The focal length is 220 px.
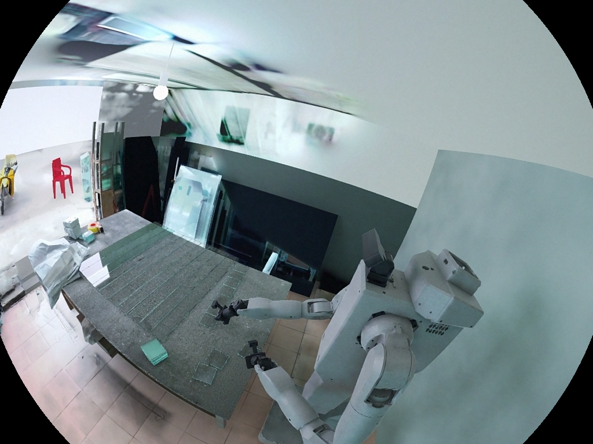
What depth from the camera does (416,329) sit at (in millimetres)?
518

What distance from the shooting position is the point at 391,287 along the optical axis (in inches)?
21.85

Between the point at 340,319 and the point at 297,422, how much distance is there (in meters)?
0.42

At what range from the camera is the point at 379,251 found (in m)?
0.50

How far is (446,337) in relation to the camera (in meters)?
0.50

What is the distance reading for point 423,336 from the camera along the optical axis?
1.702ft

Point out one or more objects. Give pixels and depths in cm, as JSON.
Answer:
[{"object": "crumpled whitish sheet", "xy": [60, 267], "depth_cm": 84.7}, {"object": "long clear glass strip", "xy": [207, 283], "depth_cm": 143.2}]

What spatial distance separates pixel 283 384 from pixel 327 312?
0.47 m

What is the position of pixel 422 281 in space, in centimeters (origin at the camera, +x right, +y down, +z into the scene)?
(33.4, 15.7, 50.0)

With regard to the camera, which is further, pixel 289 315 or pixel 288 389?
pixel 289 315

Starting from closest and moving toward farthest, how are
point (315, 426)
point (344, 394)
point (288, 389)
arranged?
point (315, 426), point (288, 389), point (344, 394)

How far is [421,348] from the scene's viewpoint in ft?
1.76

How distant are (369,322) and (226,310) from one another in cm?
82.0

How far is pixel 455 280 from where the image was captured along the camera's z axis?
47.0 cm

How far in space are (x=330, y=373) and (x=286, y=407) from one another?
21.0 cm

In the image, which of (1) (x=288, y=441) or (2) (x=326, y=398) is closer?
(2) (x=326, y=398)

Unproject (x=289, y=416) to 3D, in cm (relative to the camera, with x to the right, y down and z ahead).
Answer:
(-2.4, 69.1, 55.8)

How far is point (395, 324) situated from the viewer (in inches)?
19.26
